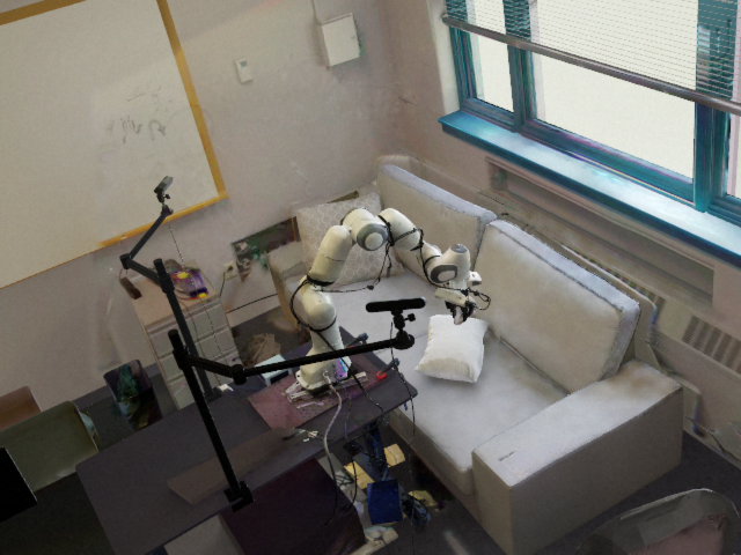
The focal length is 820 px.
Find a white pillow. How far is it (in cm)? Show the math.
Pixel: (463, 354)
Endpoints: (428, 343), (482, 352)
Span in the image = sqrt((482 - 428)**2 + (352 - 343)**2) = 55 px
Physical span ~ 24.4 cm
Depth = focal length * physical span / span in the image = 820 * 24.4 / 55 = 363.8 cm
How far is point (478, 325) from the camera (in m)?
3.774
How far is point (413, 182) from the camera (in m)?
4.339
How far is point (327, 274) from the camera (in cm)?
297.4
